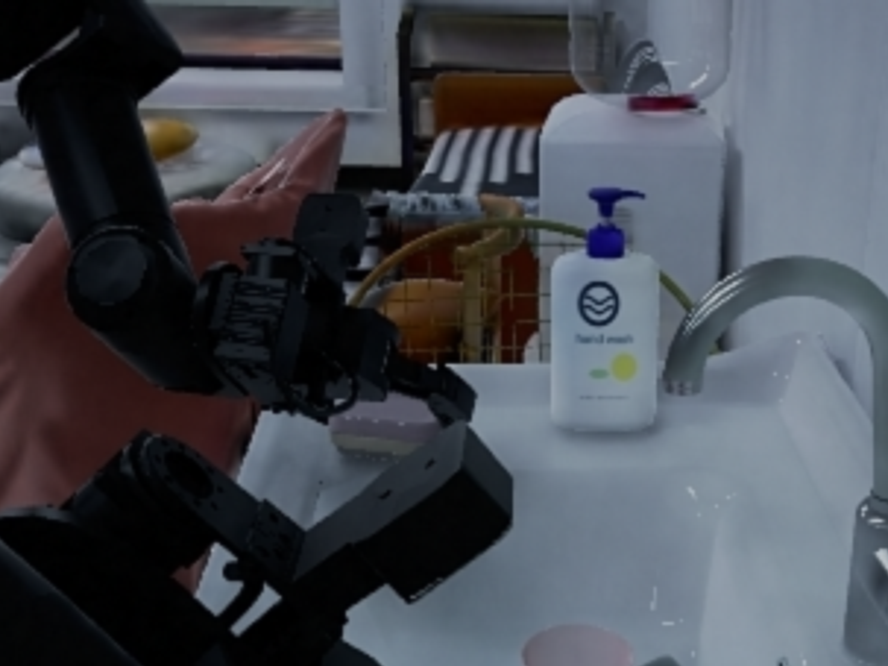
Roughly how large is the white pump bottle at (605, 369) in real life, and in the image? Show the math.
Actual size ≈ 15.4 cm
Edges: (605, 258), (605, 431)
Size in pixels = 431 - 258 = 173 px
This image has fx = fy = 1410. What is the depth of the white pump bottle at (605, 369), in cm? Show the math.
Depth = focal length · actual size / size in pixels = 1410 · 15.4 / 173 = 125.5 cm
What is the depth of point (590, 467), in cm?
118.1
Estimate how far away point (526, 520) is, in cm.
116.6
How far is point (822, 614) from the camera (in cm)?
96.5
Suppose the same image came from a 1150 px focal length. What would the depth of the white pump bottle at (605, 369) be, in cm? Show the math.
Depth = focal length · actual size / size in pixels = 1150 · 15.4 / 173 = 102.4 cm
